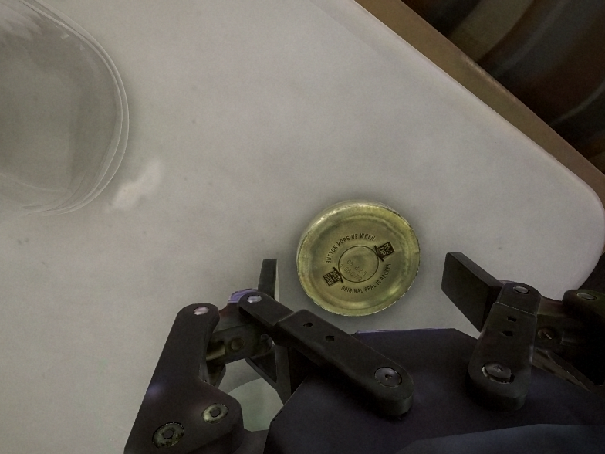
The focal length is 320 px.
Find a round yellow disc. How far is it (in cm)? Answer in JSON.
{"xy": [371, 235], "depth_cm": 16.3}
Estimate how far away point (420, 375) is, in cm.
8.2
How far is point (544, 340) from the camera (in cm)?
11.4
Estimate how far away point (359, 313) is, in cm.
17.9
